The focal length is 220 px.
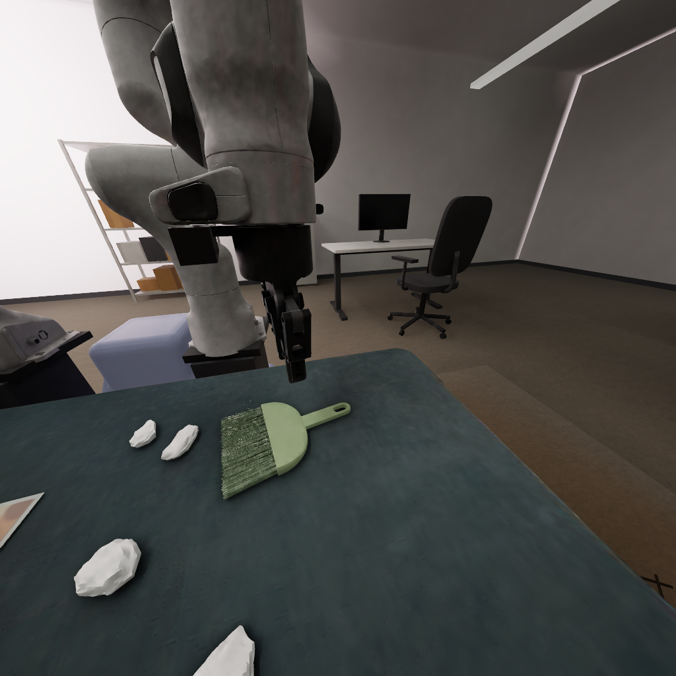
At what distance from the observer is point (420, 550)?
215 millimetres

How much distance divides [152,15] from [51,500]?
2.241ft

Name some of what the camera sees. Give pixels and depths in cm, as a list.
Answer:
- larger white paper scrap [168,454]: 29.8 cm
- small green hand brush [278,427]: 32.8 cm

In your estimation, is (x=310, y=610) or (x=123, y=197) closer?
(x=310, y=610)

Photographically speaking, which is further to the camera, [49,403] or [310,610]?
[49,403]

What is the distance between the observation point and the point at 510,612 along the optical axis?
0.591ft

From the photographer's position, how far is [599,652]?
0.163 metres

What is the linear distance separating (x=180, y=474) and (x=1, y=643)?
14.2 centimetres

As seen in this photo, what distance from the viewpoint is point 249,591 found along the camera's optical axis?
0.194m

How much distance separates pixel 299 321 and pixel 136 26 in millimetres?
526

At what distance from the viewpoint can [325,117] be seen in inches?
9.40

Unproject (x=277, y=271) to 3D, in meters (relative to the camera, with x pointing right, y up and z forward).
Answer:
(-0.055, 0.060, 0.201)

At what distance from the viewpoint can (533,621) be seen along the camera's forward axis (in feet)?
0.577

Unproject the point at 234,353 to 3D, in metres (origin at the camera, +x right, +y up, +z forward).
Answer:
(-0.243, -0.036, 0.516)

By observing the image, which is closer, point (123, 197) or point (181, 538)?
point (181, 538)

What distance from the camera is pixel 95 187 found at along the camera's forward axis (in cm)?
34.2

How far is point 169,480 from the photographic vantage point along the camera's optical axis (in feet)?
0.912

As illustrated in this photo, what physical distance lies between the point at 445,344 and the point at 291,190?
2039 millimetres
